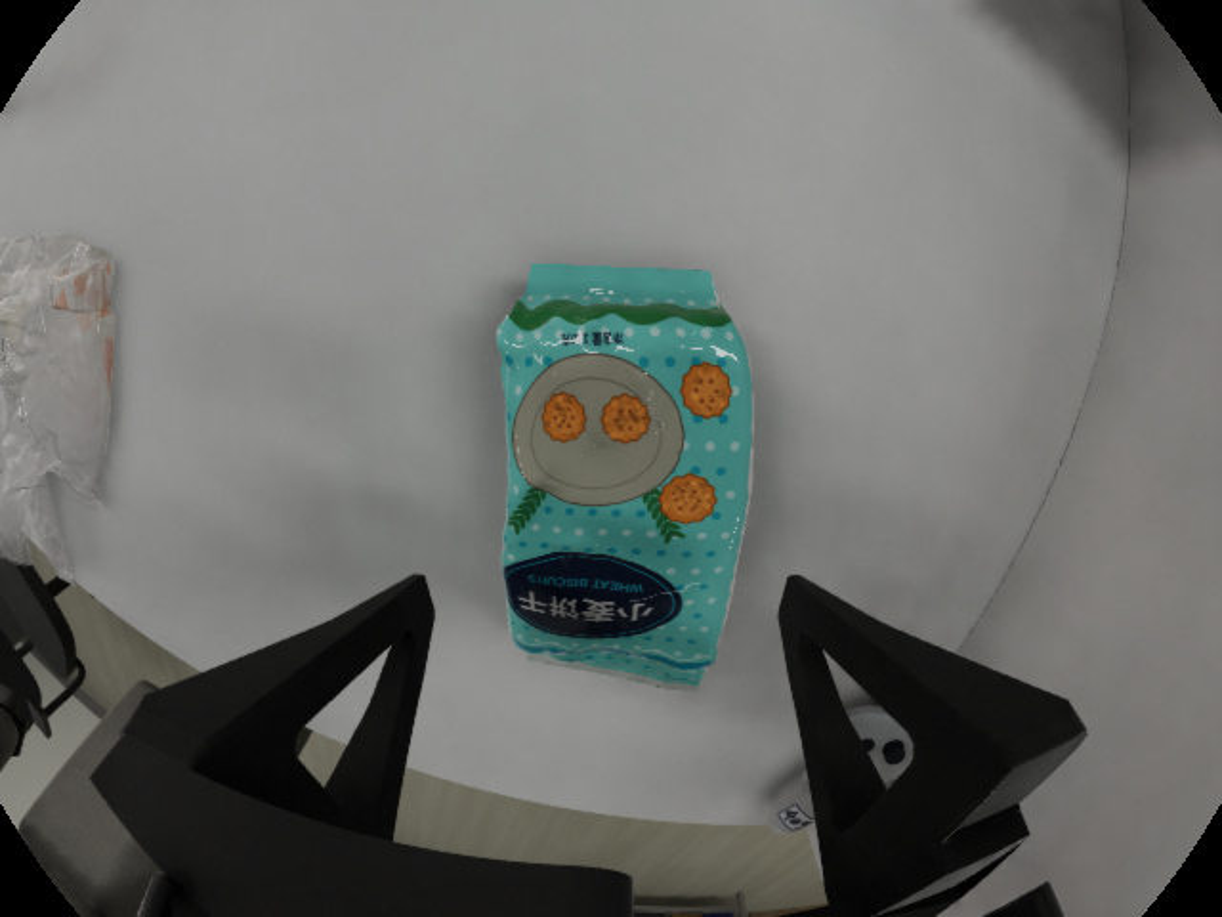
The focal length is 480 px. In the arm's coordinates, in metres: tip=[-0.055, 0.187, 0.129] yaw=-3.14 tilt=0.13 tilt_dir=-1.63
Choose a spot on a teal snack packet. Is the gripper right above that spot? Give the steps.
Teal snack packet: at (600, 409)
Going straight down, the gripper lands at: (605, 535)
Error right in the image ≈ -0.001 m
Error up in the image ≈ 0.039 m
Image right, in the arm's axes = (cos(yaw), sin(yaw)) = (cos(-3.14), sin(-3.14)) = (-1.000, -0.002)
Image up, in the arm's axes = (-sin(yaw), cos(yaw)) = (0.002, -1.000)
Move = error right * image right + error up * image up = -0.001 * (-1.000, -0.002) + 0.039 * (0.002, -1.000) = (0.001, -0.039) m
New position = tip + move = (-0.055, 0.187) + (0.001, -0.039) = (-0.054, 0.148) m
Distance to move = sqrt(0.001^2 + (-0.039)^2) = 0.039 m
Lined up (within 0.02 m)? 0.039 >= 0.02, so no
